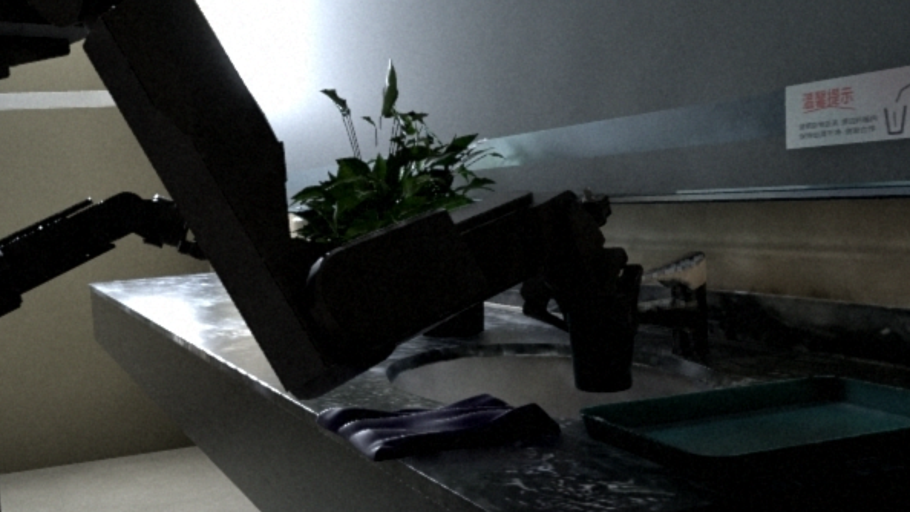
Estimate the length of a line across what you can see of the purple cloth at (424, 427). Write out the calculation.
Physical size: about 19.0 cm
Edge pixels: (340, 436), (549, 416)
Apparent size = sqrt((549 - 340)^2 + (436 - 416)^2) = 210 px
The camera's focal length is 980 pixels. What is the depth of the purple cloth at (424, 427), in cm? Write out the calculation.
Distance = focal length * physical size / apparent size = 980 * 19.0 / 210 = 88.7 cm
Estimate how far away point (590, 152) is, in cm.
145.1
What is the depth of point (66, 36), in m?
0.907
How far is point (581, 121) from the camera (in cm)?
146.6
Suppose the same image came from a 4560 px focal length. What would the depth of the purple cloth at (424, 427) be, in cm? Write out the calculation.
Distance = focal length * physical size / apparent size = 4560 * 19.0 / 210 = 412.6 cm
